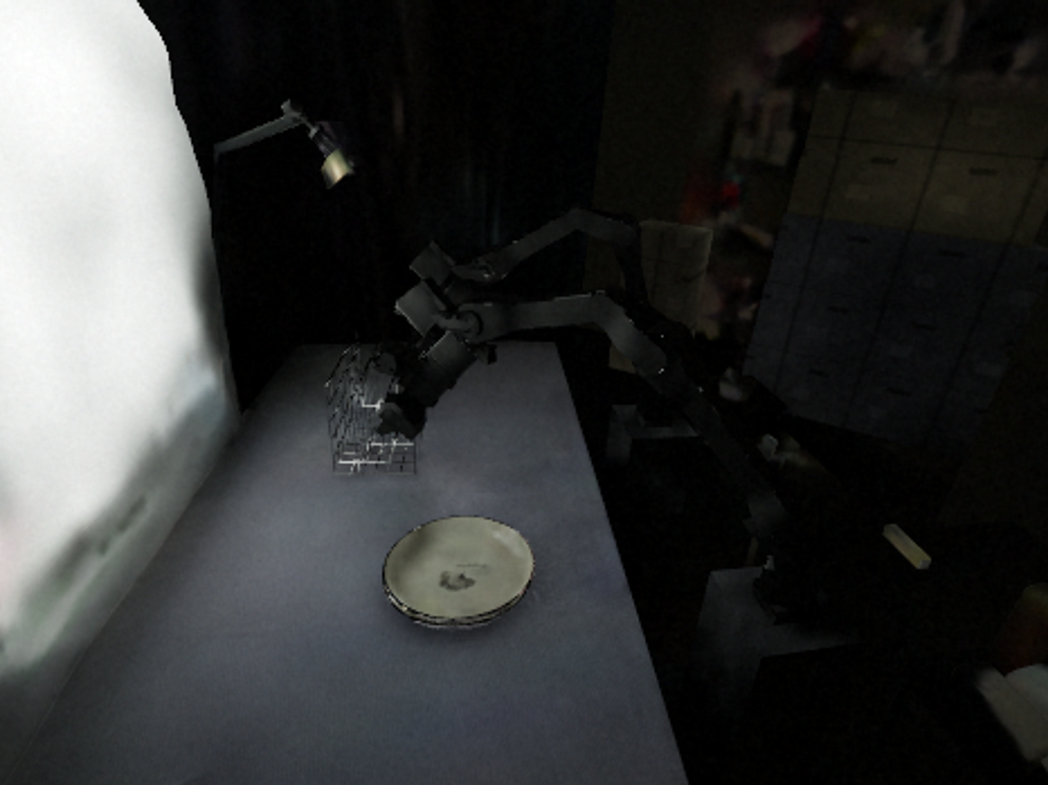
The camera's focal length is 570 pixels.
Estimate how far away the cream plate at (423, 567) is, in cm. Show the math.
True size ≈ 18.1 cm
Edge pixels: (382, 569), (535, 569)
Size in the image = 535 - 382 = 153 px
Distance from the camera = focal length · true size / size in the image = 570 · 18.1 / 153 = 67.4 cm
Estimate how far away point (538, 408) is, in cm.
115.6
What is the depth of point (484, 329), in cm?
73.6
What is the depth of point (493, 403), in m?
1.156
